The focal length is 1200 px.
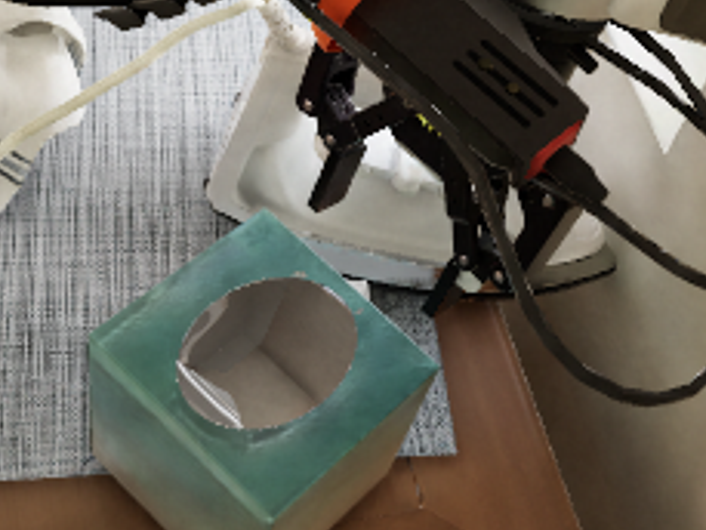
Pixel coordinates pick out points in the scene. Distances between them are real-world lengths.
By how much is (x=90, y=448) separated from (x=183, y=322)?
0.418ft

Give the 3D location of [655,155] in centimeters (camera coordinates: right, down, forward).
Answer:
(17.1, -6.2, 67.1)

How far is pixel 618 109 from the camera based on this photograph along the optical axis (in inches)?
27.88

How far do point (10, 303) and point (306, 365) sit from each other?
0.171 metres

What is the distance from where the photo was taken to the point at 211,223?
727 mm

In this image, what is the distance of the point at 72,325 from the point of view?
676 millimetres

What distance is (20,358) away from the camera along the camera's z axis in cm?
66.0

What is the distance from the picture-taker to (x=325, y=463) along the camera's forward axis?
20.04 inches

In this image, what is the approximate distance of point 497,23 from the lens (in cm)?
41.5

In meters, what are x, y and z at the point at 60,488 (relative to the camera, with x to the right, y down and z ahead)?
(-0.149, 0.114, 0.624)

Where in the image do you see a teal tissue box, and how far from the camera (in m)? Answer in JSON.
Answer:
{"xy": [272, 442], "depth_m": 0.510}

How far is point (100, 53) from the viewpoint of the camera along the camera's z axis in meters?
0.790

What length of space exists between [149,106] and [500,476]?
0.322 meters

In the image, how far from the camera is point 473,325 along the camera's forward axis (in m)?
0.711
